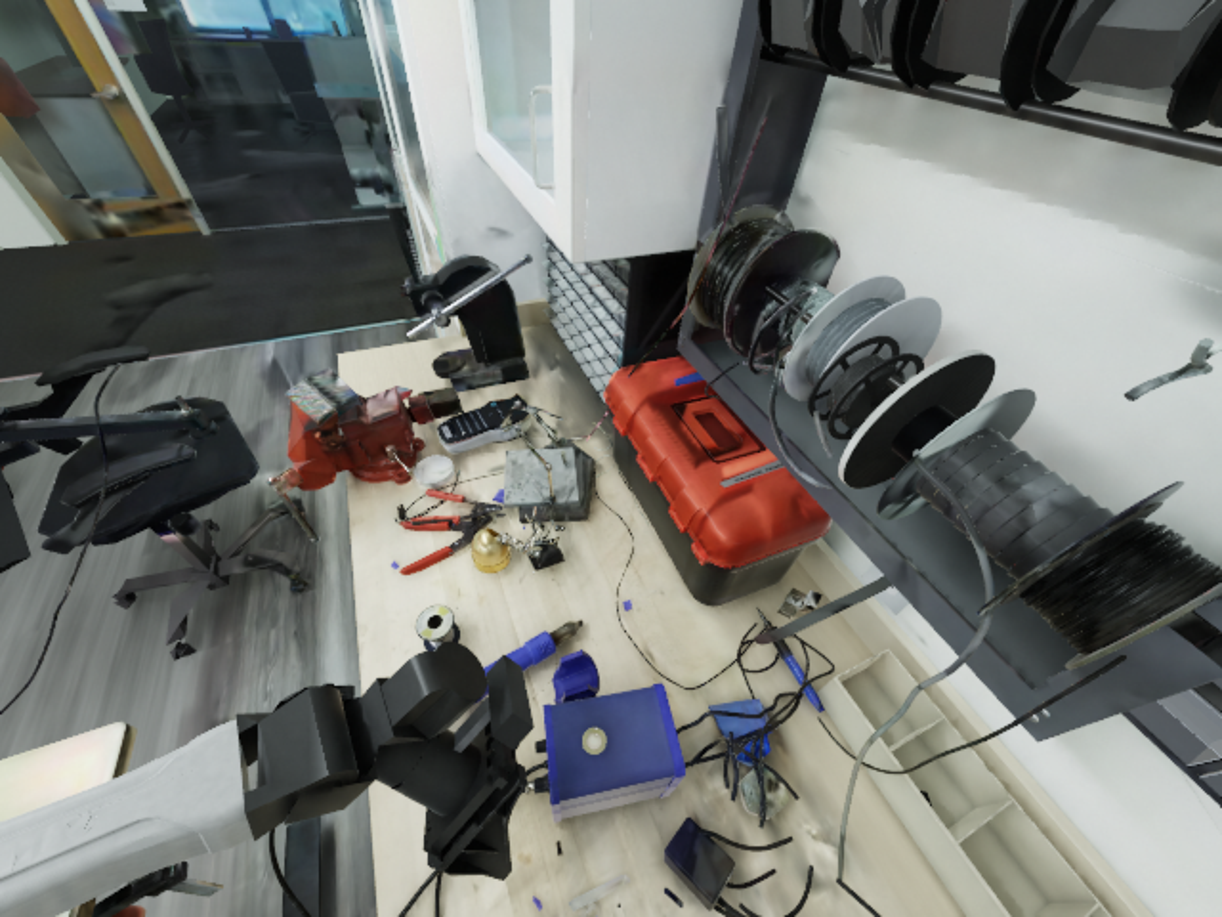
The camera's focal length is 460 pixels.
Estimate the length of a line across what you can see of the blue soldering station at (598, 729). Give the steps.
Real span ≈ 17.9 cm
Edge pixels: (534, 744), (672, 712)
Span in pixels = √((672 − 534)² + (744 − 712)²) = 142 px
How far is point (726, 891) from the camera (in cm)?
54.6
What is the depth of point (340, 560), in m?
1.841
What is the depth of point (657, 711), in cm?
54.8
